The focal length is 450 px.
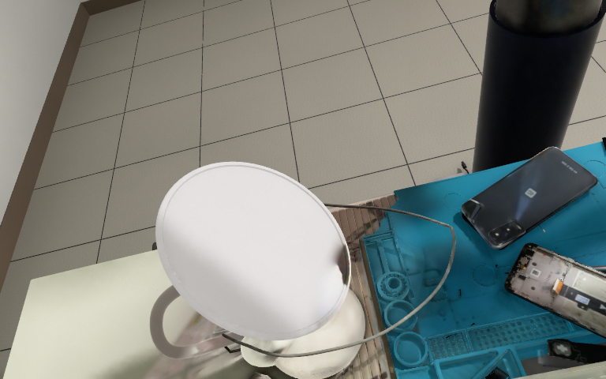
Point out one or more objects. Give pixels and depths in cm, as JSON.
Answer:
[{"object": "dark phone back cover", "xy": [506, 213], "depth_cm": 58.5}, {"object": "grey lamp cord", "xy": [316, 353], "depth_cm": 50.0}, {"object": "white desk lamp", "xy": [285, 278], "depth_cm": 38.9}]

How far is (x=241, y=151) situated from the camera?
73.31 inches

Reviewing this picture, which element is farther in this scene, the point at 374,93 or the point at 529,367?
the point at 374,93

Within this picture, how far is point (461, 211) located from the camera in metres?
0.604

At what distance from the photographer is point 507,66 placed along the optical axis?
31.50 inches

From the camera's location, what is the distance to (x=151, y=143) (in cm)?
202.7

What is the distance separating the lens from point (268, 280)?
380mm

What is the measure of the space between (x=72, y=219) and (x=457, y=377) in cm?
175.7

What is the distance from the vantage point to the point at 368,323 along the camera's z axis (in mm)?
559

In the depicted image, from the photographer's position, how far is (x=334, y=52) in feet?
6.961

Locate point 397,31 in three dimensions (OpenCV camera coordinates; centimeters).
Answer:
(44.1, -74.0, 211.0)

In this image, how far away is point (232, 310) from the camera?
34.8cm

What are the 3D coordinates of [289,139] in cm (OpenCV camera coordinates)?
(-5.3, -20.5, 184.3)

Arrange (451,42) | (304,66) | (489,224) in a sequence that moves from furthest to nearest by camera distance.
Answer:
(304,66) > (451,42) > (489,224)

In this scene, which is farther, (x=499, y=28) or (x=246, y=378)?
(x=499, y=28)

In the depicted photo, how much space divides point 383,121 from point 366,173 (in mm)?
266

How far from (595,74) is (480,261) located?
59.17 inches

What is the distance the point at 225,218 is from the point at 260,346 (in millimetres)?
197
